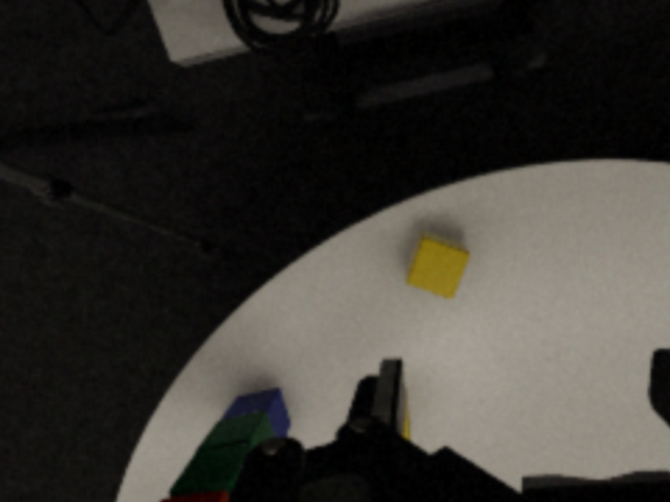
Give the depth of pixel x=517, y=333 relative to the camera.
46.8 centimetres

which is deeper pixel x=283, y=23 or pixel x=492, y=29
pixel x=492, y=29

Quick one: depth of pixel x=570, y=165?
42.6 centimetres

Give me the range from the camera to the green cube at x=249, y=422.
45.1 centimetres

Work out how far pixel x=414, y=377 is from the camera's viewpoint.
49.6 centimetres

i need the depth for pixel x=339, y=23
45.9 centimetres

How much distance separates the camera from pixel x=221, y=428?
45.9 centimetres

In three-dimensional space, how far apart are the green cube at x=249, y=422 and pixel x=339, y=23?
39.8 centimetres

